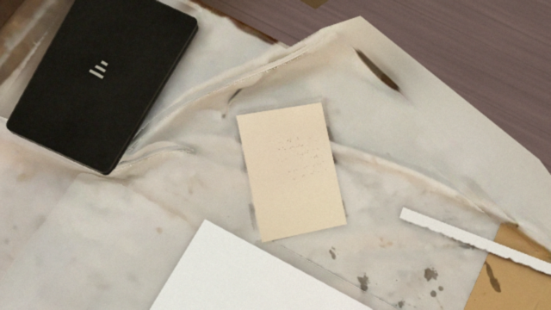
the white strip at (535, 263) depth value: 97.9 cm
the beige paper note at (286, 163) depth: 103.7 cm
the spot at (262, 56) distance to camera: 111.3 cm
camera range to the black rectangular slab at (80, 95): 104.7 cm
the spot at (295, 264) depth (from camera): 98.4 cm
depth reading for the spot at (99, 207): 101.6 cm
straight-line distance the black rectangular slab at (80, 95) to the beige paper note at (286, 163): 37.4 cm
